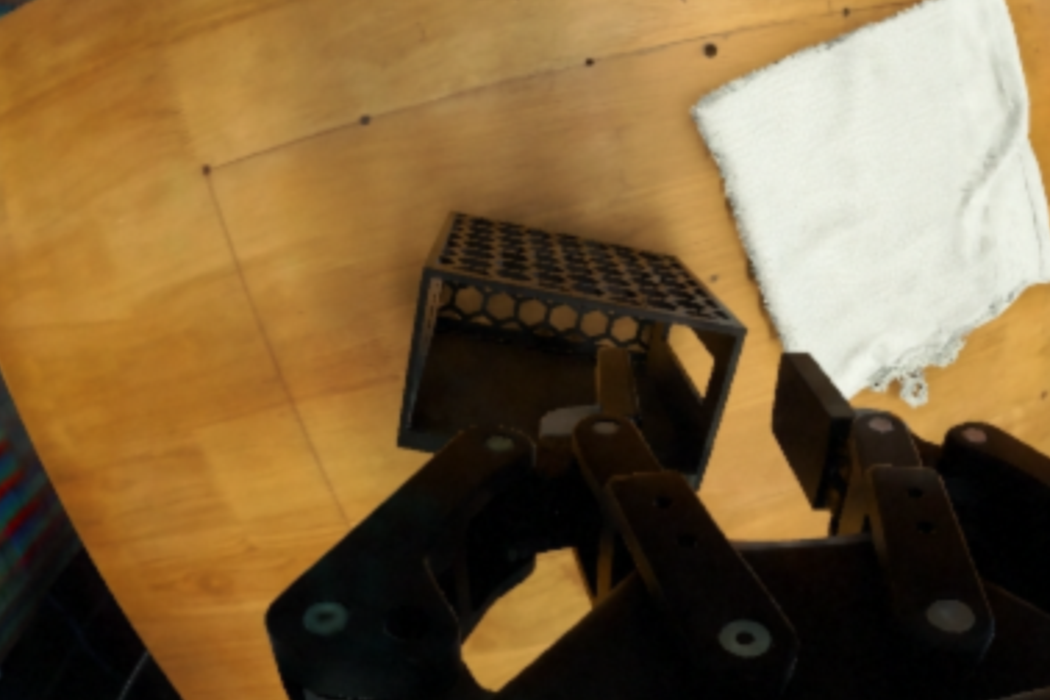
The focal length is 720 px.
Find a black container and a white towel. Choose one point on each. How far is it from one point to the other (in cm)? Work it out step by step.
Black container: pixel (454, 393), depth ≈ 33.2 cm
White towel: pixel (843, 148), depth ≈ 40.3 cm
Gap across the image ≈ 24.8 cm
Depth gap = 40.3 - 33.2 = 7.1 cm
Distance = √(gap across the image² + depth gap²) = √(24.8² + 7.1²) = 25.8 cm
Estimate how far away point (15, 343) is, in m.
0.386
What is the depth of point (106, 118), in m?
0.363
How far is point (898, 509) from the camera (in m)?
0.092
